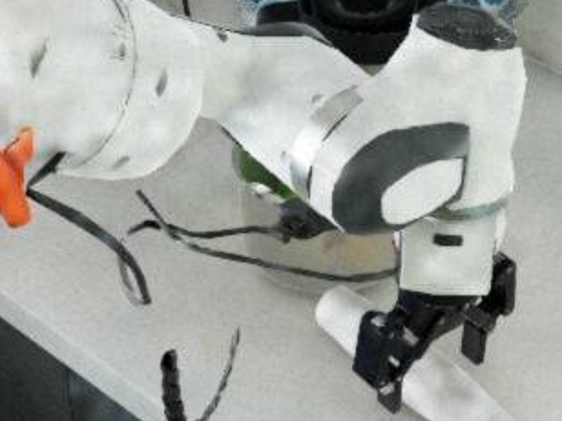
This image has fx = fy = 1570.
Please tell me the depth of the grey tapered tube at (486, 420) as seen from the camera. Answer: Approximately 48.6 inches.
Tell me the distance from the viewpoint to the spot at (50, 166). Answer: Approximately 32.8 inches.
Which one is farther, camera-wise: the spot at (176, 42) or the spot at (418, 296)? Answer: The spot at (418, 296).
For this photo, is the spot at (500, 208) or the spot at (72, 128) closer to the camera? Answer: The spot at (72, 128).
